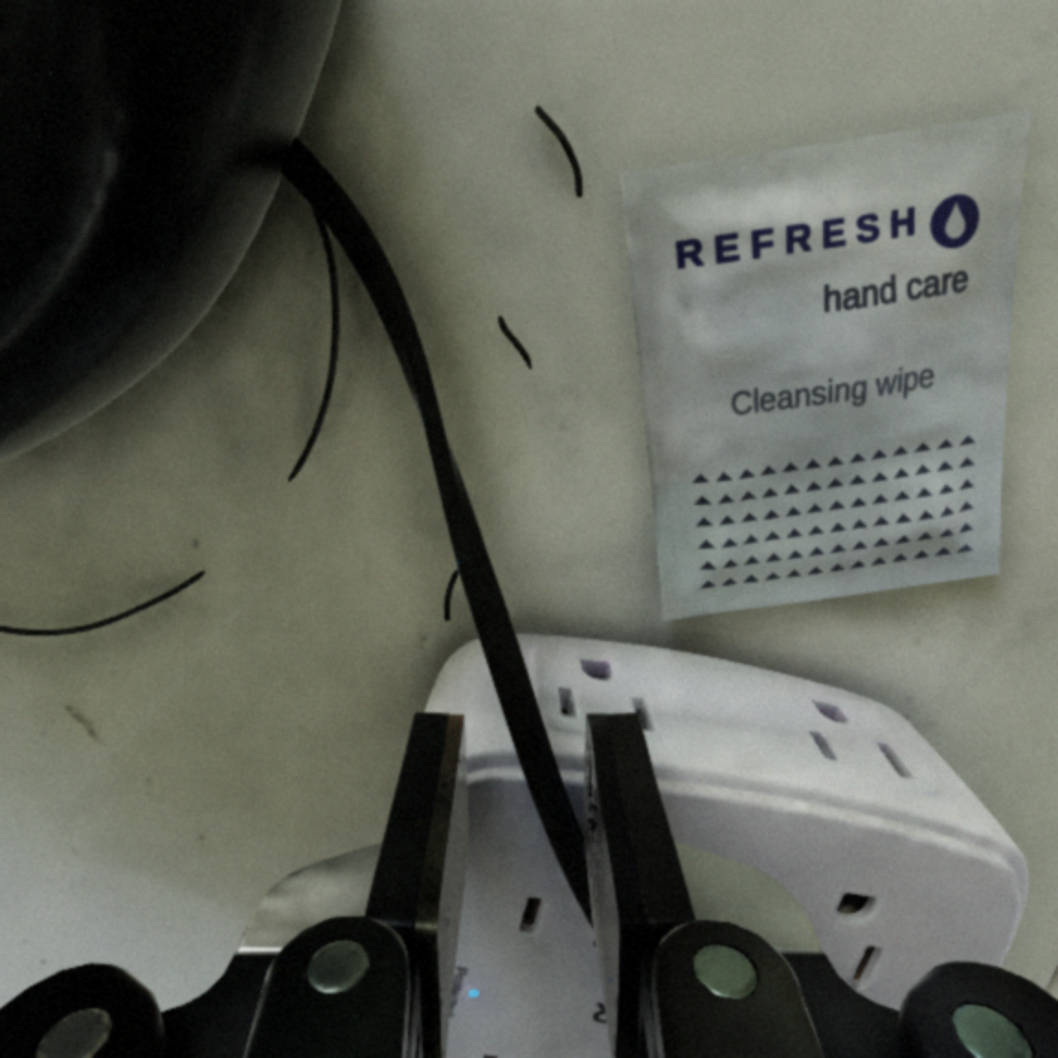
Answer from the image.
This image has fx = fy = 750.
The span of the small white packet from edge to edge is six centimetres.
